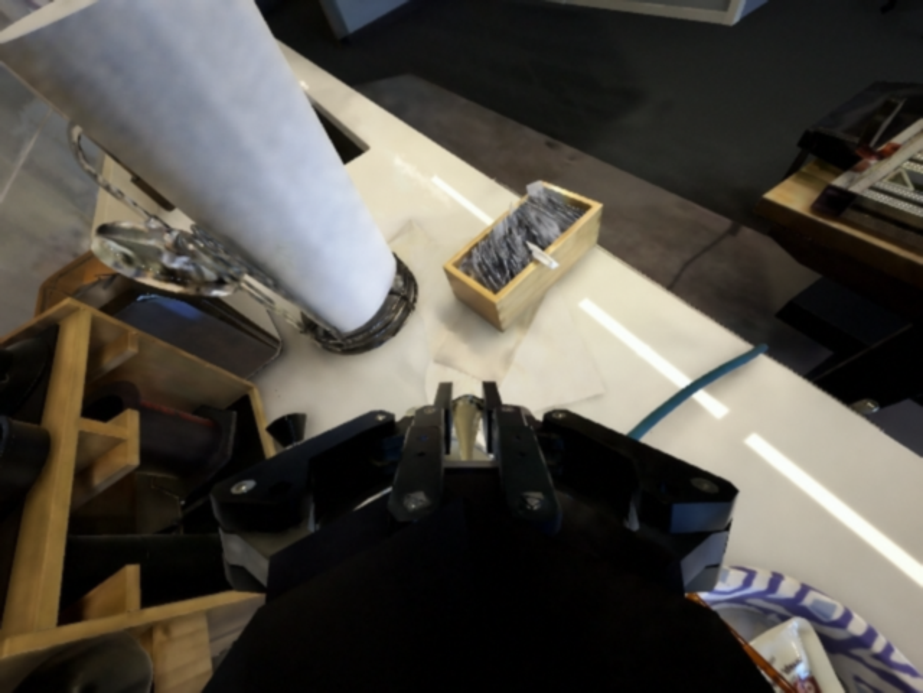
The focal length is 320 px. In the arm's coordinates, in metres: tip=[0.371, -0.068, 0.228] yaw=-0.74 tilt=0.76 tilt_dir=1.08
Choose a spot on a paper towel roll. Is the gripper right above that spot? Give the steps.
Paper towel roll: at (124, 85)
Spot straight below the gripper: (504, 457)
Offset right in the image ≈ -0.162 m
Offset up in the image ≈ 0.151 m
Image right, in the arm's axes = (cos(yaw), sin(yaw)) = (cos(-0.74), sin(-0.74)) = (0.738, -0.674)
Image up, in the arm's axes = (-sin(yaw), cos(yaw)) = (0.674, 0.738)
Move = offset right × image right + offset up × image up = -0.162 × (0.738, -0.674) + 0.151 × (0.674, 0.738) = (-0.018, 0.221) m
Goal = tip + move = (0.371, -0.068) + (-0.018, 0.221) = (0.353, 0.153) m
Length of the move = √((-0.018)² + 0.221²) = 0.222 m
Lined up (within 0.02 m)? 0.222 ≥ 0.02, so no
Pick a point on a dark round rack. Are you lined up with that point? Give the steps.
Dark round rack: at (319, 334)
Spot straight below the gripper: (504, 457)
Offset right in the image ≈ -0.221 m
Offset up in the image ≈ 0.156 m
Image right, in the arm's axes = (cos(yaw), sin(yaw)) = (cos(-0.74), sin(-0.74)) = (0.738, -0.674)
Image up, in the arm's axes = (-sin(yaw), cos(yaw)) = (0.674, 0.738)
Move = offset right × image right + offset up × image up = -0.221 × (0.738, -0.674) + 0.156 × (0.674, 0.738) = (-0.058, 0.264) m
Goal = tip + move = (0.371, -0.068) + (-0.058, 0.264) = (0.313, 0.196) m
Length of the move = √((-0.058)² + 0.264²) = 0.270 m
Lined up (within 0.02 m)? 0.270 ≥ 0.02, so no
